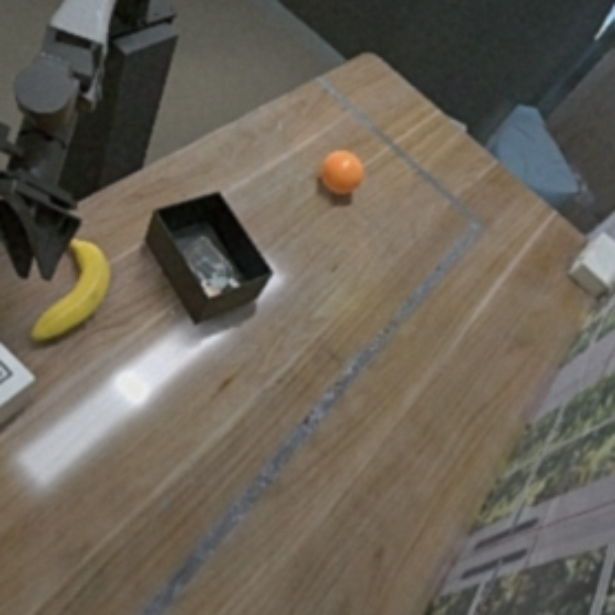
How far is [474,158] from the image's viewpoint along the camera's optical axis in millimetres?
1379

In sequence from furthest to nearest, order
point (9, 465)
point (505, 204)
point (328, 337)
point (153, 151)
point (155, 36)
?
point (153, 151) > point (505, 204) > point (155, 36) > point (328, 337) > point (9, 465)

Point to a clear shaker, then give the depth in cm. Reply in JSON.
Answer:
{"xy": [211, 259], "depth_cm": 92.1}

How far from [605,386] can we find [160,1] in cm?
106.8

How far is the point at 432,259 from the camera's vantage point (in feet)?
3.83

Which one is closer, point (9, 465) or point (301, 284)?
point (9, 465)

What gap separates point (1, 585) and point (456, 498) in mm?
593

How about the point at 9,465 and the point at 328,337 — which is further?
the point at 328,337

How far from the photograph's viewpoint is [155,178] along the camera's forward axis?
1014 millimetres

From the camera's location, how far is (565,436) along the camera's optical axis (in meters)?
0.90

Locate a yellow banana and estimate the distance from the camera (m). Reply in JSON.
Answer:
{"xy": [47, 326], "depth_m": 0.797}

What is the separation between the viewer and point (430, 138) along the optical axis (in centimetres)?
135.5

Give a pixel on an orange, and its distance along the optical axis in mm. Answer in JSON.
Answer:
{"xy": [341, 169], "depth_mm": 1097}

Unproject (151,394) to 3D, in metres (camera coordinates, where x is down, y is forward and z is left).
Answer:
(0.112, 0.837, 0.205)

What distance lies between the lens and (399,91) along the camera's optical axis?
55.13 inches

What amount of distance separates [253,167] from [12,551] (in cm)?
69.4

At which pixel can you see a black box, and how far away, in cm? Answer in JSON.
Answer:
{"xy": [200, 215], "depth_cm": 97.9}

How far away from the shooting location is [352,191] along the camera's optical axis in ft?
3.86

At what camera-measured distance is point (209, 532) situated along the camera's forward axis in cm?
78.4

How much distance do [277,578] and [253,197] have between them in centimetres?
58.9

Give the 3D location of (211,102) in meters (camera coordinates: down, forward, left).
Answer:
(-0.810, 2.407, 0.380)
